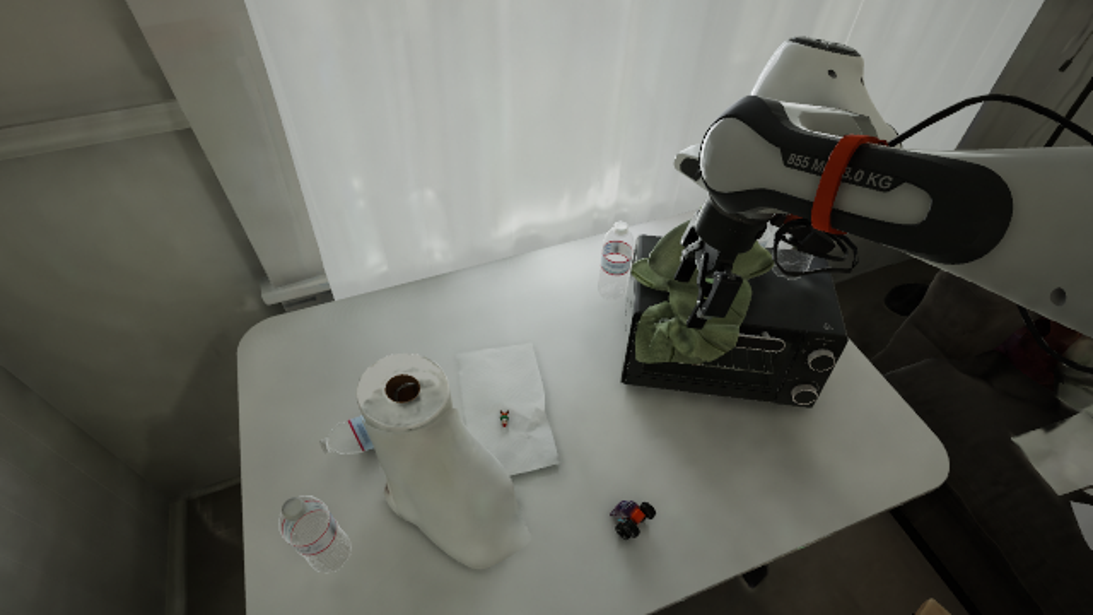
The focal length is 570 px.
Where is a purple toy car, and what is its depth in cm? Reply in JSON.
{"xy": [632, 516], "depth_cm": 88.1}
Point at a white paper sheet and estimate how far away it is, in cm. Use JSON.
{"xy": [530, 448], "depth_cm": 101.0}
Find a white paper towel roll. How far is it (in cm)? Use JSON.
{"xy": [426, 486], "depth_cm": 80.8}
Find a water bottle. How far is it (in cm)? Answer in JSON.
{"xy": [309, 535], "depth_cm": 76.2}
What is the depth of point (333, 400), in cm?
107.5
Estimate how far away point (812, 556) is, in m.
1.62
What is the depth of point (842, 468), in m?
1.00
